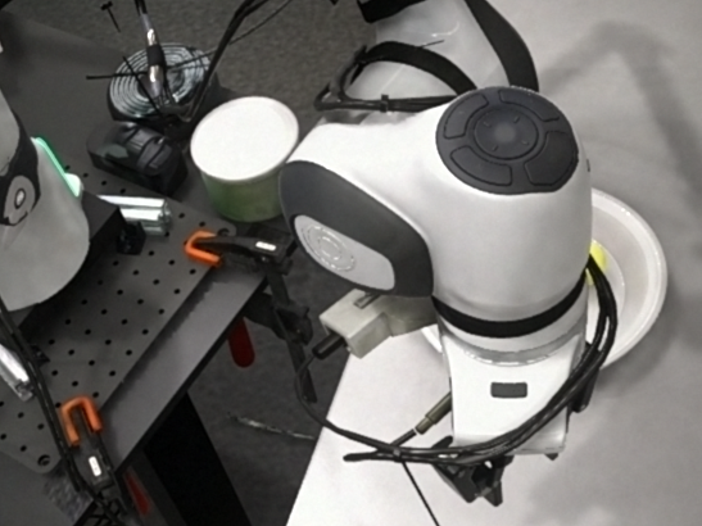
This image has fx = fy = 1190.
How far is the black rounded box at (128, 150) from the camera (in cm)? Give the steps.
Actual size ≈ 11.0 cm
Endpoints: (89, 134), (187, 174)
Size in the image = √((187 − 89)² + (174 − 134)²) = 106 px
Distance = focal length × actual size / size in the image = 1190 × 11.0 / 106 = 123.5 cm
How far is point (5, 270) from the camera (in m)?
1.05
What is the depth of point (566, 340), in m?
0.68
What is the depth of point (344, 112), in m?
0.68
